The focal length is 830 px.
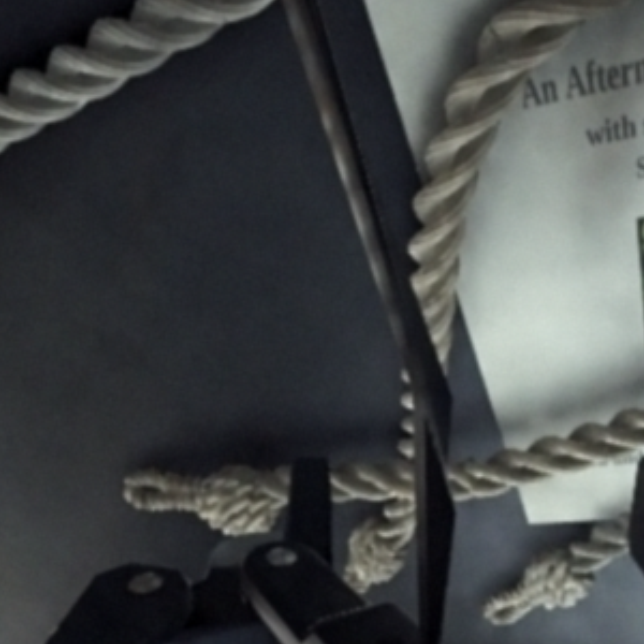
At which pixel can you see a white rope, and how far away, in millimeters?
[533, 37], 141 millimeters

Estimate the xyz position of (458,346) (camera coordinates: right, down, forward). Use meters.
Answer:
(0.035, 0.007, 0.211)

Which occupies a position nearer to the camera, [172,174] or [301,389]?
[172,174]

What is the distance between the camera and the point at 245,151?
7.01 inches

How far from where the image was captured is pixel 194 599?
0.114 m

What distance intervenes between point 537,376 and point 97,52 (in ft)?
0.413

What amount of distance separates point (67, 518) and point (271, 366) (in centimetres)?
13.4

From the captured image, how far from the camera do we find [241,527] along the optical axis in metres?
0.249

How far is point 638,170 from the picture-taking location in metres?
0.164

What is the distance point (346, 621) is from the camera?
3.63 inches

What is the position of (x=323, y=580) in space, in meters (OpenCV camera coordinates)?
(0.000, 0.035, 0.109)

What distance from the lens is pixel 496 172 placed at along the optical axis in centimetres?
16.9

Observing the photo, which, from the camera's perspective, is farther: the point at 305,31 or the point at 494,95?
the point at 494,95

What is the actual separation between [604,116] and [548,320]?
0.178 ft

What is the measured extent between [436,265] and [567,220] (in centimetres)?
2.9

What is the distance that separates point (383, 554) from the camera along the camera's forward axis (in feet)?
0.886

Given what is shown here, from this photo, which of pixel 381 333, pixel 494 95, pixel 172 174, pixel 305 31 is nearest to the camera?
pixel 305 31

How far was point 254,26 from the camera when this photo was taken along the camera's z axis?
15.8cm
